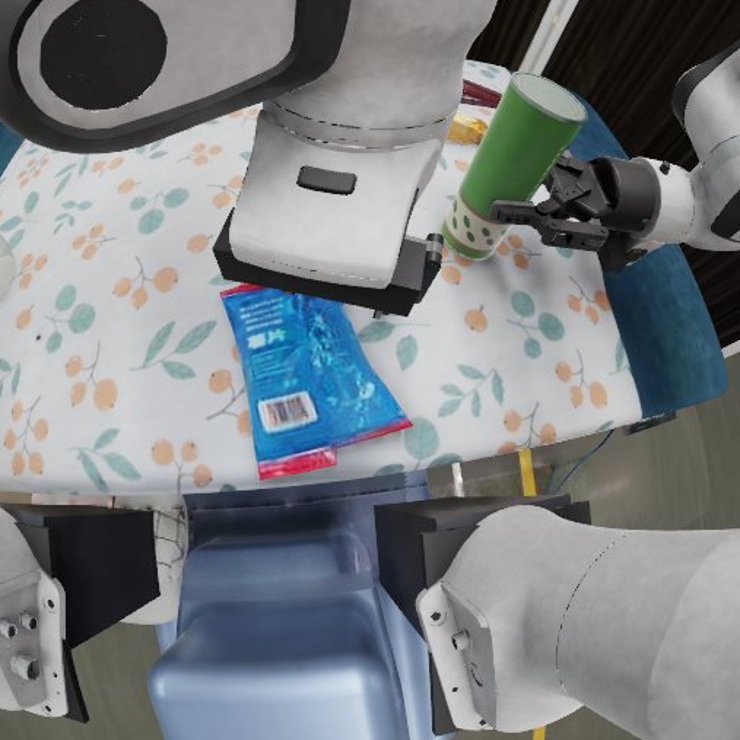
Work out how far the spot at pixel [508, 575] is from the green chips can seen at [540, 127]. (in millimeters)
Roughly 308 mm.
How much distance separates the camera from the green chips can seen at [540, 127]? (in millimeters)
211 mm.
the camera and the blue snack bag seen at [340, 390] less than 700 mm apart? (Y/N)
Y
